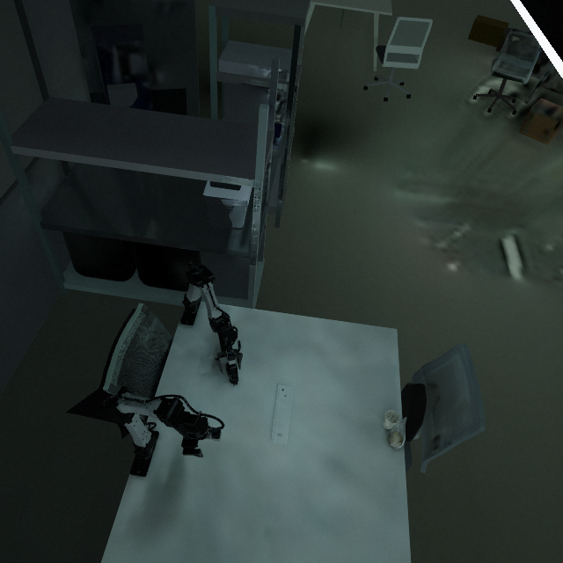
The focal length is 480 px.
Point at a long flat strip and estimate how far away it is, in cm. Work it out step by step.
Position in the image: (285, 393)
Opposite edges: (278, 443), (286, 385)
Size in pixels = √((286 − 278)² + (443 − 385)²) = 59 px
Physical size ≈ 29.1 cm
Distance from the camera = focal length × physical size ÷ size in pixels = 480 × 29.1 ÷ 59 = 236.7 cm
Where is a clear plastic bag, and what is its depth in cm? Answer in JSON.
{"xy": [399, 435], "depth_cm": 213.1}
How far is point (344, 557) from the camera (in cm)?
189.0
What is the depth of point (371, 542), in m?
1.935
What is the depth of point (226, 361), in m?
2.437
